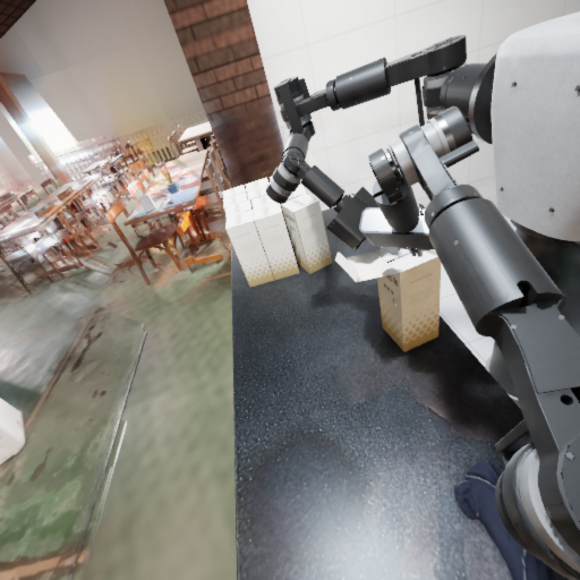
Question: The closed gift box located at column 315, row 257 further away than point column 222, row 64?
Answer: No

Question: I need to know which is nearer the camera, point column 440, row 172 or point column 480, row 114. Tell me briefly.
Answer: Point column 440, row 172.

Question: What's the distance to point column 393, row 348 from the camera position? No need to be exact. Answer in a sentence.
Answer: The depth is 82 centimeters.

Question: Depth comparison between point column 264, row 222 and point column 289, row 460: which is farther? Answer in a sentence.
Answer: Point column 264, row 222, it's more distant.

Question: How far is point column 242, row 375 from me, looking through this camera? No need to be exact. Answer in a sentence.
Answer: That's 88 centimeters.

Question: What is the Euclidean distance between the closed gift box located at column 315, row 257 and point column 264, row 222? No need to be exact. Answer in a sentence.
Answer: I'd say 22 centimeters.

